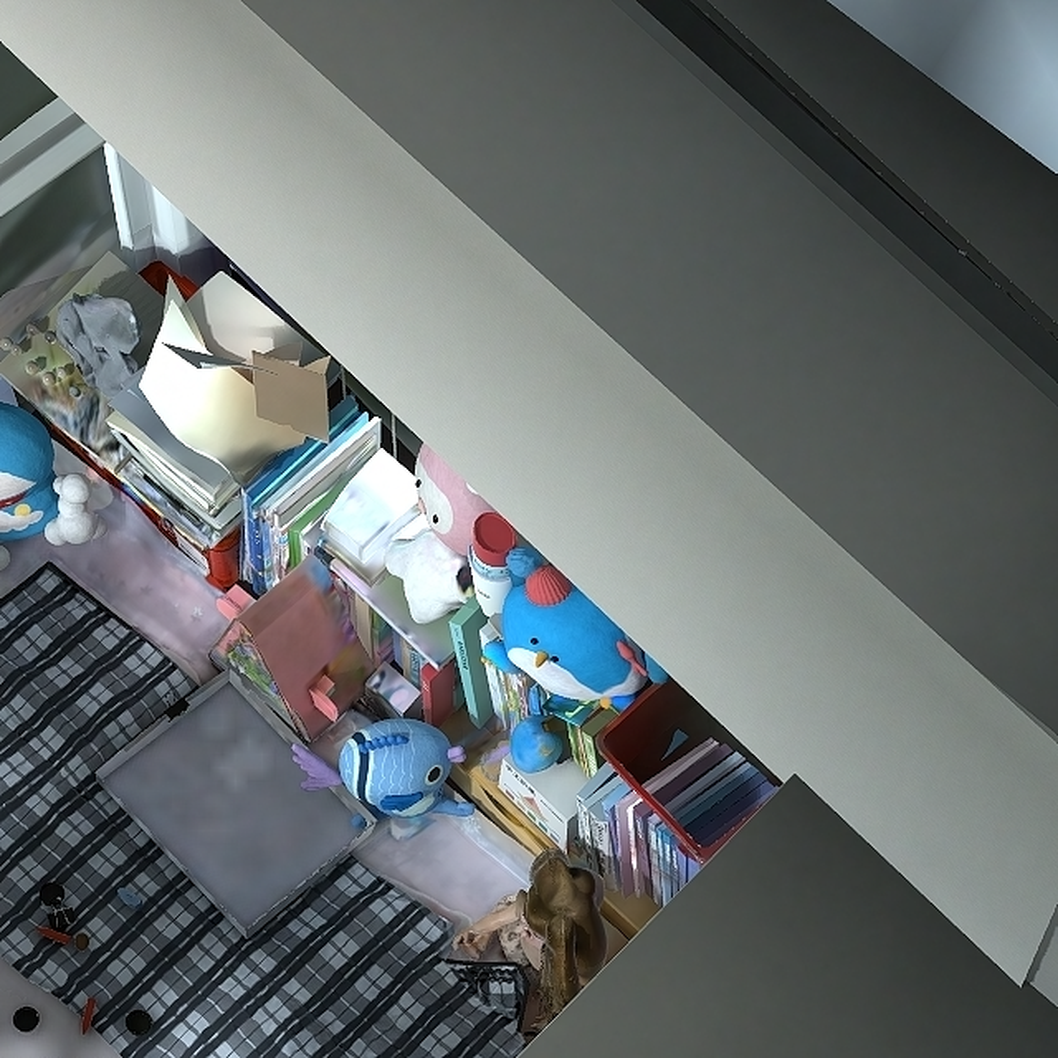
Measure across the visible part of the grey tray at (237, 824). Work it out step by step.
Physical size ≈ 22.5 cm
Opposite edges: (172, 860), (298, 740)
Apparent size = √((298 − 172)² + (860 − 740)²) = 174 px
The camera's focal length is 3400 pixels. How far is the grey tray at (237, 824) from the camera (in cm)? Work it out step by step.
Depth = focal length × physical size / apparent size = 3400 × 22.5 / 174 = 439.7 cm
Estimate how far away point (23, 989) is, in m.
4.291
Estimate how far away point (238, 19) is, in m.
2.590
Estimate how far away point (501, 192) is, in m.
3.018
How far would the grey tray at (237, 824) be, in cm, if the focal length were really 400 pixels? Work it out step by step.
Depth = focal length × physical size / apparent size = 400 × 22.5 / 174 = 51.7 cm
